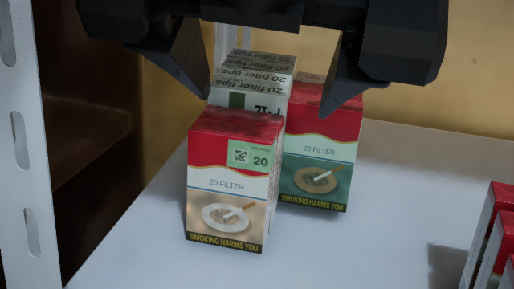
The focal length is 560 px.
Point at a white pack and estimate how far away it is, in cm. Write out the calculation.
Location: (278, 79)
Endpoints: (221, 66), (291, 87)
Apparent span = sqrt((291 - 221)**2 + (87 - 66)**2) = 73 px
Actual span ~ 5.8 cm
Distance from the camera = focal length * actual span / apparent span = 560 * 5.8 / 73 = 44.5 cm
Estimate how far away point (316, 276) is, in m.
0.375
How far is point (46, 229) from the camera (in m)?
0.270
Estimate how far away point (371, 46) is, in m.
0.265
